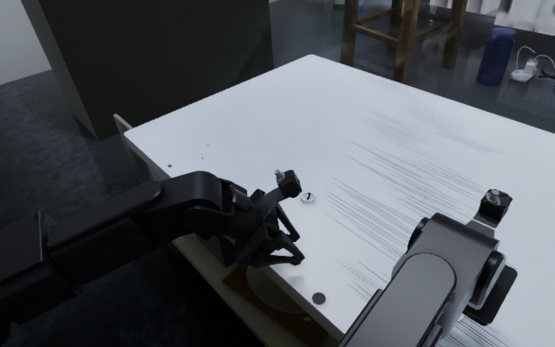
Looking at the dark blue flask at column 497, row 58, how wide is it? Approx. 0.12 m
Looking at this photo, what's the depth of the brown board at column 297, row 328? Approx. 0.86 m
